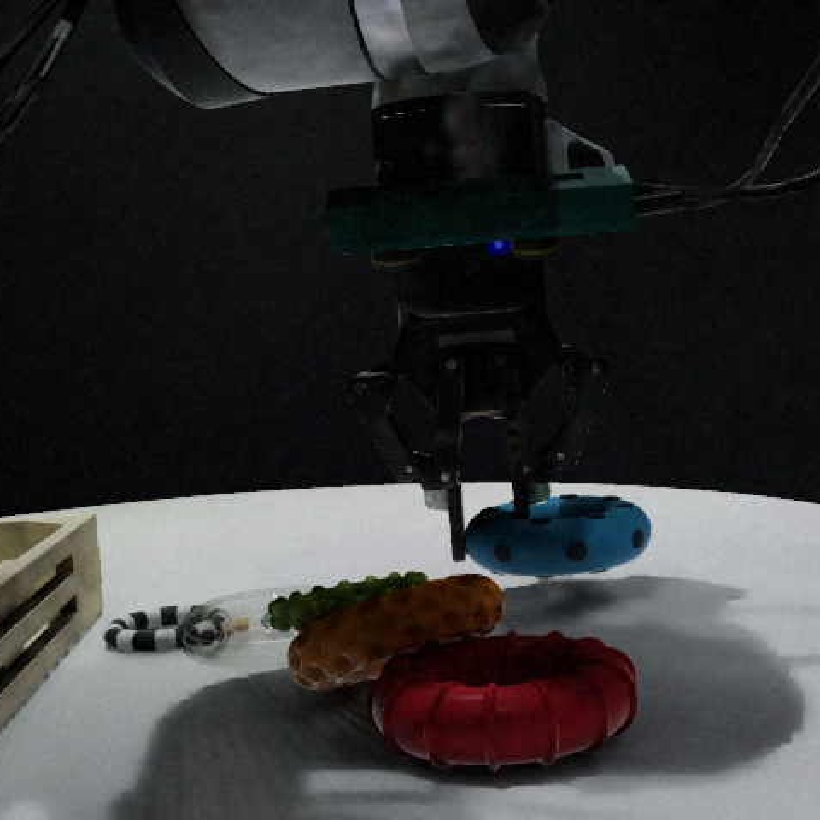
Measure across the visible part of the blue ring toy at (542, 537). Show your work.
Real size ~ 9.5 cm
Edge pixels: (463, 546), (650, 526)
Apparent size = sqrt((650 - 463)**2 + (546 - 526)**2) = 188 px
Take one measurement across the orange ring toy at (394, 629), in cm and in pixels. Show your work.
Real size ~ 8.6 cm
Edge pixels: (289, 669), (500, 589)
Apparent size = sqrt((500 - 289)**2 + (669 - 589)**2) = 226 px
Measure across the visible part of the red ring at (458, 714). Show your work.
Real size ~ 9.4 cm
Edge pixels: (367, 711), (637, 689)
Apparent size = sqrt((637 - 367)**2 + (711 - 689)**2) = 271 px
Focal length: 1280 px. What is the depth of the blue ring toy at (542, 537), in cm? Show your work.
Depth = focal length * real size / apparent size = 1280 * 9.5 / 188 = 64.7 cm
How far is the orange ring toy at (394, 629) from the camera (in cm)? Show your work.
Depth = focal length * real size / apparent size = 1280 * 8.6 / 226 = 48.7 cm
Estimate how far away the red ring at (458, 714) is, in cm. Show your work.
Depth = focal length * real size / apparent size = 1280 * 9.4 / 271 = 44.4 cm
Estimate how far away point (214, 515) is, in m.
1.032
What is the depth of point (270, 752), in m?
0.451
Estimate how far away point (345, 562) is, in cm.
79.6
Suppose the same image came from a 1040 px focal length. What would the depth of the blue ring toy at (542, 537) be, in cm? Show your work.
Depth = focal length * real size / apparent size = 1040 * 9.5 / 188 = 52.6 cm
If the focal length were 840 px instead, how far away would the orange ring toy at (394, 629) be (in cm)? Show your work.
Depth = focal length * real size / apparent size = 840 * 8.6 / 226 = 32.0 cm
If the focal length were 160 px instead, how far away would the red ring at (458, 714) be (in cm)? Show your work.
Depth = focal length * real size / apparent size = 160 * 9.4 / 271 = 5.5 cm
